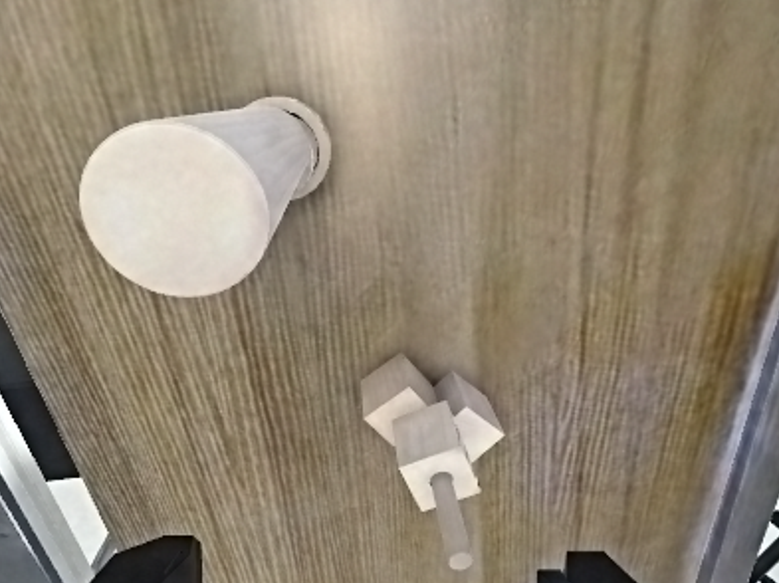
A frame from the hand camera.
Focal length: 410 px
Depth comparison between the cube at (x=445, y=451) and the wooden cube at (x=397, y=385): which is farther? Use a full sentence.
Ranking the cube at (x=445, y=451) and the wooden cube at (x=397, y=385) by depth, the farther comes out as the wooden cube.
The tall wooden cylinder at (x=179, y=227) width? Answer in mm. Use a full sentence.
Edge to edge, the tall wooden cylinder at (x=179, y=227) spans 37 millimeters.
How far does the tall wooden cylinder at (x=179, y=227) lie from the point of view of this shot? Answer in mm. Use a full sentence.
The z-distance from the camera to the tall wooden cylinder at (x=179, y=227) is 67 millimeters.
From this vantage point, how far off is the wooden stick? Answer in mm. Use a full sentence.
The wooden stick has a depth from the camera of 172 millimeters.
